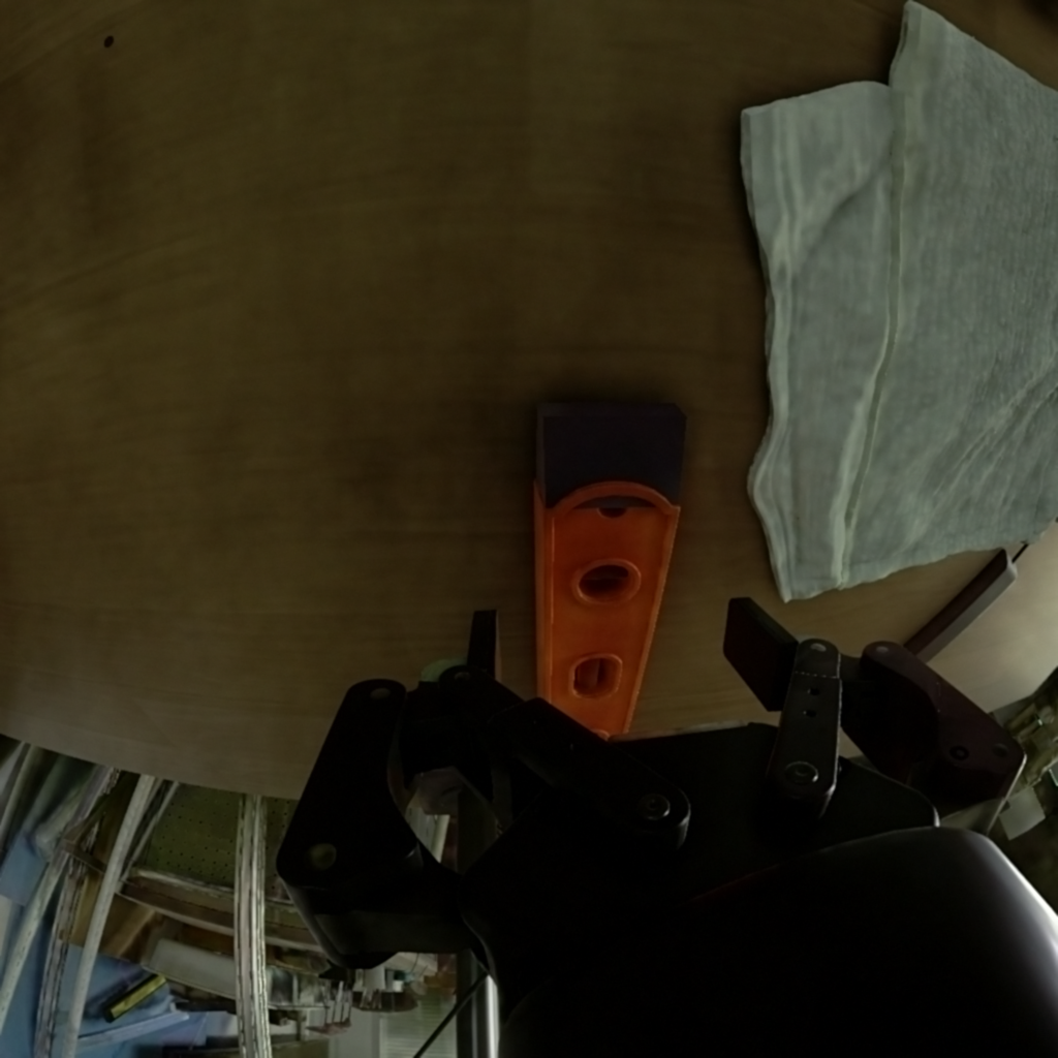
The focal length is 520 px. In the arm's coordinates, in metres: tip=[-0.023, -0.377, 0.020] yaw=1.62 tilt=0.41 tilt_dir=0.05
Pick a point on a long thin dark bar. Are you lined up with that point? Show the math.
Long thin dark bar: pixel (931, 639)
Spot straight below the gripper: (598, 560)
Offset right in the picture: about 0.213 m
Offset up in the picture: about -0.072 m
Picture right, in the arm's axes = (cos(yaw), sin(yaw)) = (cos(1.62), sin(1.62)) = (-0.049, 0.999)
Picture up, in the arm's axes = (-sin(yaw), cos(yaw)) = (-0.999, -0.049)
Move = offset right * picture right + offset up * picture up = 0.213 * (-0.049, 0.999) + (-0.072) * (-0.999, -0.049) = (0.061, 0.216) m
Goal = tip + move = (-0.023, -0.377) + (0.061, 0.216) = (0.038, -0.161) m
Distance to move = sqrt(0.061^2 + 0.216^2) = 0.224 m
Lined up (within 0.02 m)? 0.224 >= 0.02, so no
